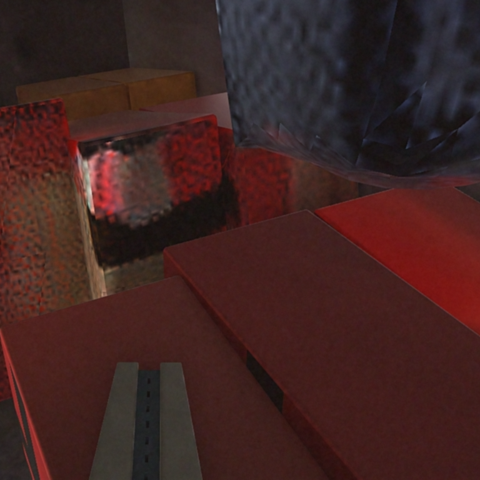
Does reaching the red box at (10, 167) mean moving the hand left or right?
left
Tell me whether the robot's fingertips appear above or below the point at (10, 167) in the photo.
below
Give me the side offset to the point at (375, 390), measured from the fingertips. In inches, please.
right 2.0 in
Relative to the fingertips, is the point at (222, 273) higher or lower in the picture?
higher
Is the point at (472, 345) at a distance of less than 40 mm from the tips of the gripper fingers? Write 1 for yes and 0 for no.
0
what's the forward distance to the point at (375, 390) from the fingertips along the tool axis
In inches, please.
roughly 0.6 in
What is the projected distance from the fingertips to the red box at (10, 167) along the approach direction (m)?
roughly 0.139 m
